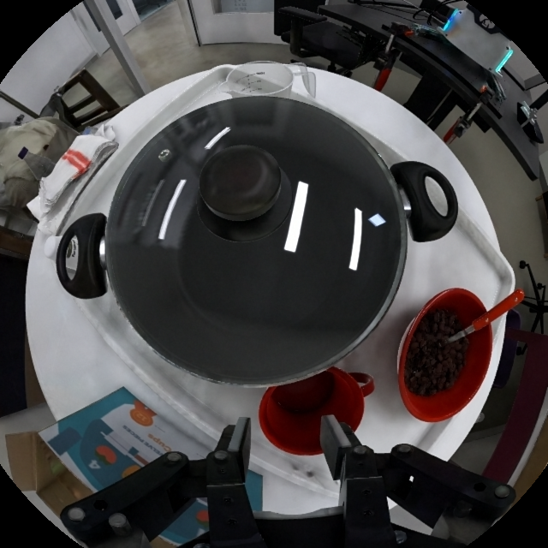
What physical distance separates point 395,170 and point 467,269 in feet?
0.73

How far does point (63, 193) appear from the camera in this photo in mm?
245

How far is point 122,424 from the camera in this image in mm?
182

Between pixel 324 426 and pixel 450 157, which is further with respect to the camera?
pixel 450 157

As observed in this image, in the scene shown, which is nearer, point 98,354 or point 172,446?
point 172,446

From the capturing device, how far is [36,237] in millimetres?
274

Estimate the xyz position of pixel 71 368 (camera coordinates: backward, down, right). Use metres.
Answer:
(-0.245, 0.152, -0.326)

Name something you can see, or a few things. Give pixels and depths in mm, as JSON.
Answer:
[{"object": "dark brown chair", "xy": [101, 95], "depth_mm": 404}, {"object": "glass pot lid", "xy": [271, 196], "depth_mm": 111}, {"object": "clear measuring cup", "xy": [262, 84], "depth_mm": 250}, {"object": "white towel", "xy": [78, 167], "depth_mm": 236}, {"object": "red bowl", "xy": [465, 313], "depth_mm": 227}, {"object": "black pot", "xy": [408, 180], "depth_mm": 169}]

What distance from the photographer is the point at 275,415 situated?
0.20 meters

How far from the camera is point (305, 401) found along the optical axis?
24.1cm

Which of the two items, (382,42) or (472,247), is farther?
(382,42)

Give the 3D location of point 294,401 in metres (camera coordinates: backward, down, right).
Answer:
(-0.241, 0.149, 0.025)

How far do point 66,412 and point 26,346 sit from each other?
495 millimetres

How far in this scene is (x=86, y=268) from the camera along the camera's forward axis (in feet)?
0.50

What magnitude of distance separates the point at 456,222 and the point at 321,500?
474 mm

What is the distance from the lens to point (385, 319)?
25.5 cm

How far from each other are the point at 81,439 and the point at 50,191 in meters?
0.35

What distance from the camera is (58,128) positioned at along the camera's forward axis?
369mm
